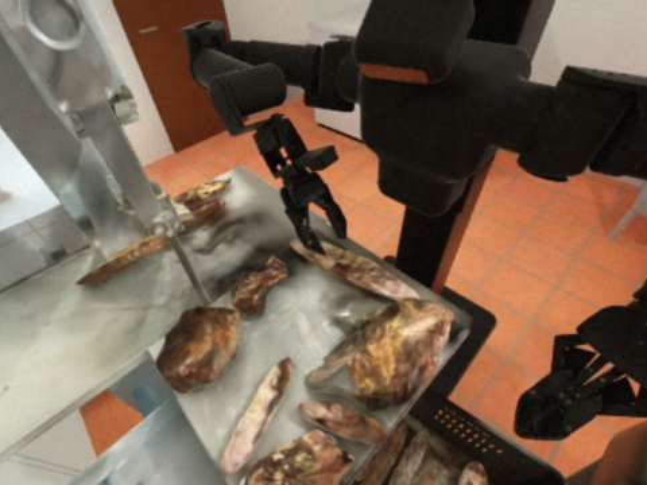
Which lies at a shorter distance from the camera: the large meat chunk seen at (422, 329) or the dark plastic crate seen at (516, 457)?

The large meat chunk

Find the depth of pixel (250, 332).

62.3 centimeters

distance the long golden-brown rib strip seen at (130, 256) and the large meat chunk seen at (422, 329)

67.5 centimeters

